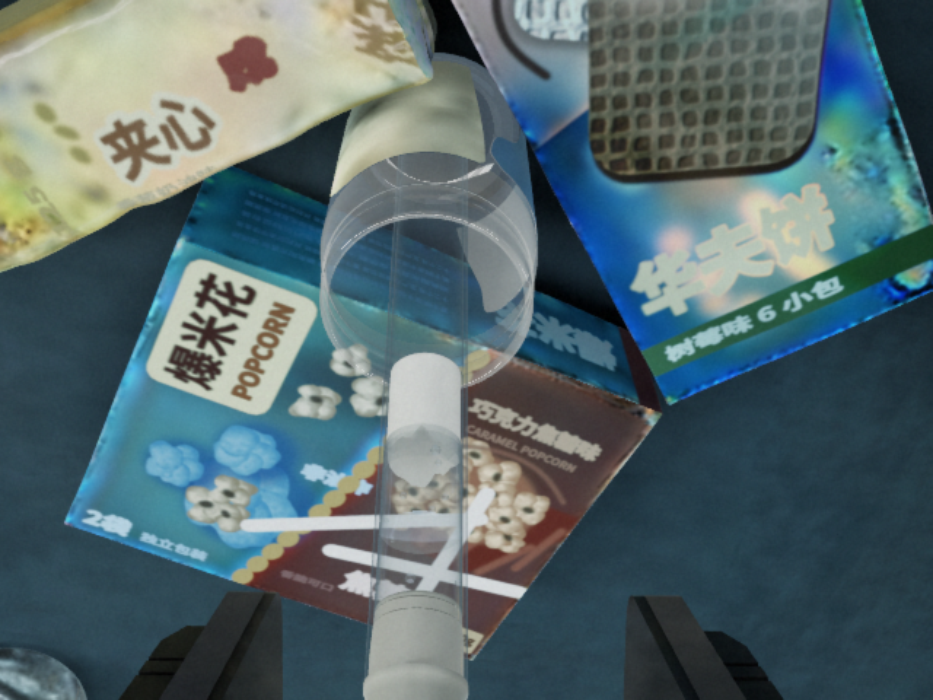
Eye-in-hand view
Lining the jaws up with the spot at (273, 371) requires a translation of 58mm left and 11mm up.
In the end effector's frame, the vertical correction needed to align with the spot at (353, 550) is 59mm down.
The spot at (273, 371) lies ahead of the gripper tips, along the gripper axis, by 204mm.
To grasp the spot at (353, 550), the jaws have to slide left.
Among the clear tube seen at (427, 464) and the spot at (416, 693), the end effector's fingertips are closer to the spot at (416, 693).
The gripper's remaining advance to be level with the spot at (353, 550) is 237mm.
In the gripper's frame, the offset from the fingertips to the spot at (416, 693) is 7mm left, 27mm down and 52mm forward.
